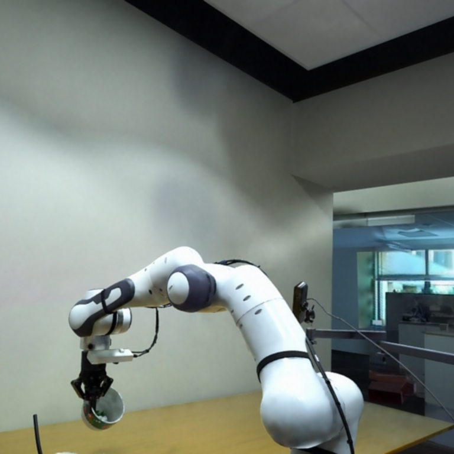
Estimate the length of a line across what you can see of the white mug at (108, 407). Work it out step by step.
Real size ≈ 13.3 cm
Edges: (83, 422), (122, 400)
Size in the image = √((122 - 83)² + (422 - 400)²) = 45 px
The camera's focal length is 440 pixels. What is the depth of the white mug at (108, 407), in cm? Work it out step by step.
Distance = focal length · real size / size in the image = 440 · 13.3 / 45 = 130.0 cm
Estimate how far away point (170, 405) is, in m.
2.19
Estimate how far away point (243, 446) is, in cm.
169.6
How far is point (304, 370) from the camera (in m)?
0.75
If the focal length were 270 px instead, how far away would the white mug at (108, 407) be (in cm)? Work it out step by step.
Distance = focal length · real size / size in the image = 270 · 13.3 / 45 = 79.8 cm
